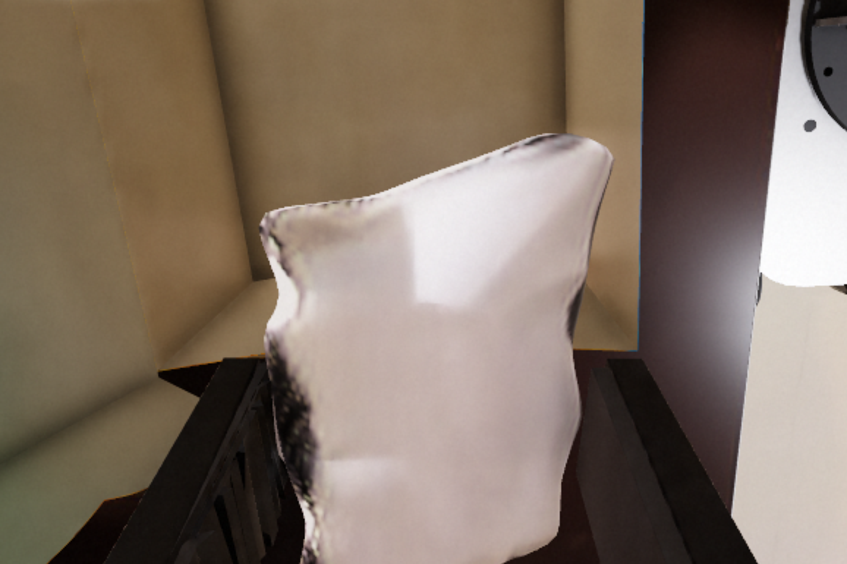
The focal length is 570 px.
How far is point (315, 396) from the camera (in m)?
0.098
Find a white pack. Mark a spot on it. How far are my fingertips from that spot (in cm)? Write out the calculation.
Where the fingertips would meet: pixel (433, 421), depth ~ 11.0 cm
White pack: pixel (372, 290), depth ~ 9.1 cm
Ahead = object depth - fingertip depth = 9.1 - 11.0 = -1.9 cm
Right of the fingertips ~ -1.0 cm
Down from the fingertips ~ -2.6 cm
Total distance = sqrt(ahead**2 + right**2 + down**2) = sqrt((-1.9)**2 + (-1.0)**2 + (-2.6)**2) = 3.4 cm
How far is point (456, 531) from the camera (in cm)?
11.3
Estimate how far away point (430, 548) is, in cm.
11.1
